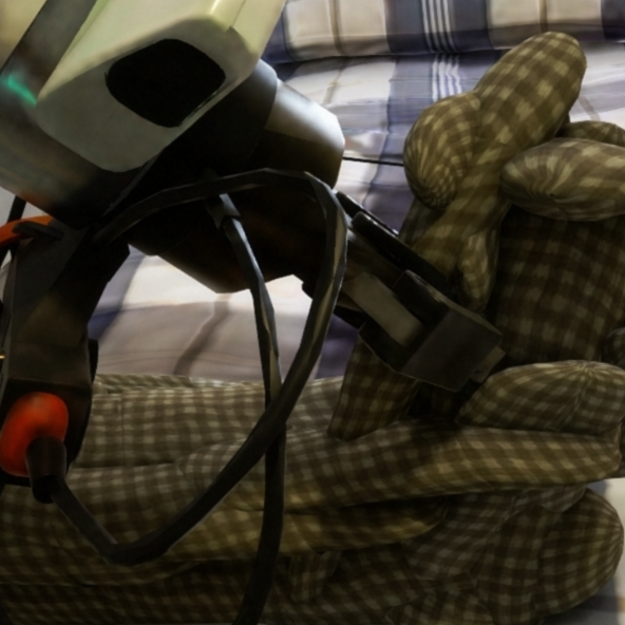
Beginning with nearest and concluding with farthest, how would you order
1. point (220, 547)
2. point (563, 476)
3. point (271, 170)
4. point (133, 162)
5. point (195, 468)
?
point (271, 170), point (133, 162), point (563, 476), point (220, 547), point (195, 468)

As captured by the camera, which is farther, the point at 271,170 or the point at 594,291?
the point at 594,291

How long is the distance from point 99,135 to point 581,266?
0.602 feet

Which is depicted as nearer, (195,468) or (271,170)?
(271,170)

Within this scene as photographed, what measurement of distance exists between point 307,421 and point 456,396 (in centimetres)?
6.7

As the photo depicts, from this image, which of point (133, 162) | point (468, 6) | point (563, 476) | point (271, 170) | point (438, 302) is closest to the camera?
point (271, 170)

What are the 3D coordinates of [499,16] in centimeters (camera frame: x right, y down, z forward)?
(26.1, -41.2, 121.7)

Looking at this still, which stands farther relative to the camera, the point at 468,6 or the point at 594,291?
the point at 468,6

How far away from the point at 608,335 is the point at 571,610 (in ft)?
0.40

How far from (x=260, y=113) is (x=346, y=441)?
0.444ft

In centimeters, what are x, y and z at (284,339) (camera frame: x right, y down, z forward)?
(-1.8, 1.7, 56.7)

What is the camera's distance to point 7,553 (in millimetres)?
358

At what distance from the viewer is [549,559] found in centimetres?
34.9

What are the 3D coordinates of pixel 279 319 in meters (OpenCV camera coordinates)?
(-0.022, 0.004, 0.586)

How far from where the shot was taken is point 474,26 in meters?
1.23

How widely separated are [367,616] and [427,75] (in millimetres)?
987

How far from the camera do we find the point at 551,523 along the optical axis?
347 mm

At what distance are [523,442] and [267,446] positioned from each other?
0.17 metres

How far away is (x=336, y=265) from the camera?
190 mm

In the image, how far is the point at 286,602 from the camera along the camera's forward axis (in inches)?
14.85

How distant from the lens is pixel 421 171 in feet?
1.01

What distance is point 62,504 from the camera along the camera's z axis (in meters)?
0.21

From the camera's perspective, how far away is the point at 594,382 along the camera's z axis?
30.8 centimetres
